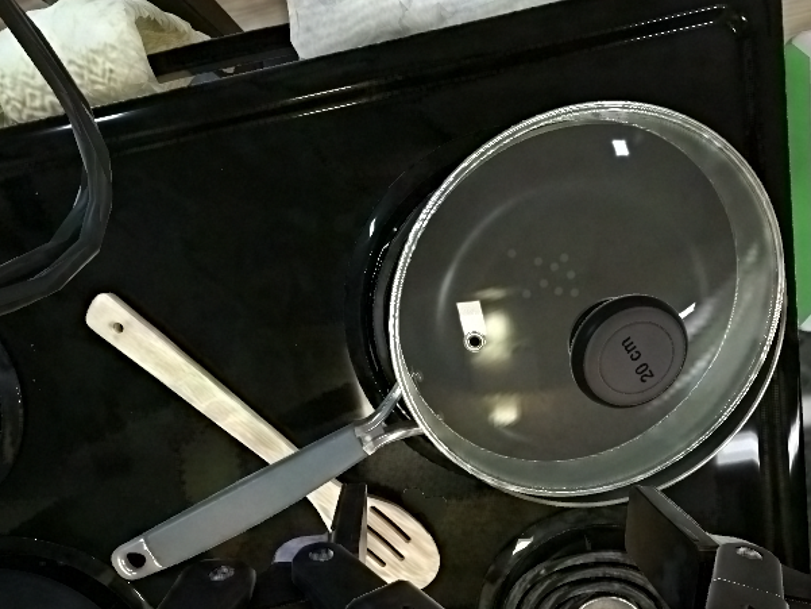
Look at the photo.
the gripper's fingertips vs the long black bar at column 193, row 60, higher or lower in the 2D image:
Lower.
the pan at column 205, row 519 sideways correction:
13.0 cm left.
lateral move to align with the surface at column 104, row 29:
23.1 cm left.
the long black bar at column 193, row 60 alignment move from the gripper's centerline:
18.0 cm left, 22.5 cm up.
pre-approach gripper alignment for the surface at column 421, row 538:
1.5 cm left, 11.3 cm down.
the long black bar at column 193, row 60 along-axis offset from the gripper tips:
28.4 cm.
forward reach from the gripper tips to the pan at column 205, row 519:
10.8 cm.
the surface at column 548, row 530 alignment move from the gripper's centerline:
7.4 cm right, 10.8 cm down.
